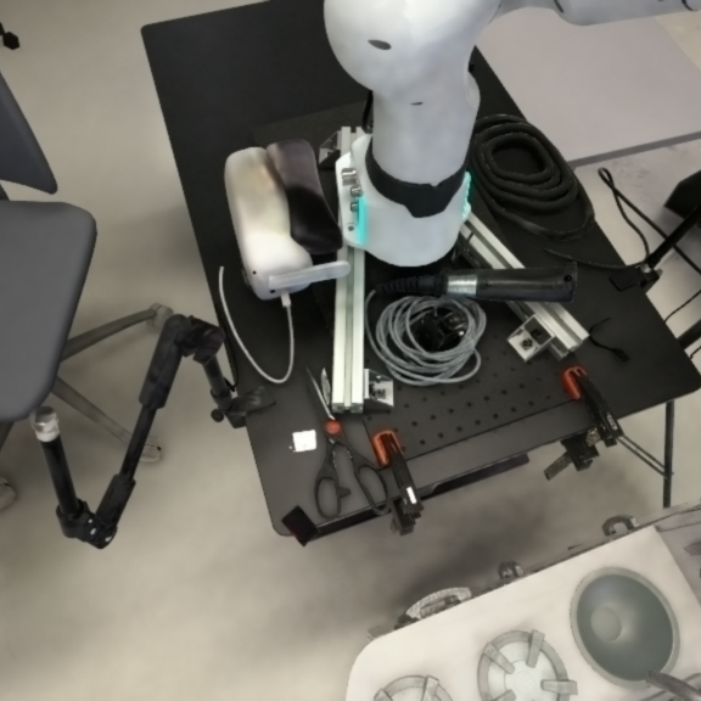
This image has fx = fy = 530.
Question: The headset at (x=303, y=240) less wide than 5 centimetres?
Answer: nope

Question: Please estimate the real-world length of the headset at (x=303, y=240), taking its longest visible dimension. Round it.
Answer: 18 centimetres

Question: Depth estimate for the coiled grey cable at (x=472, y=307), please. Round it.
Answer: 71 centimetres

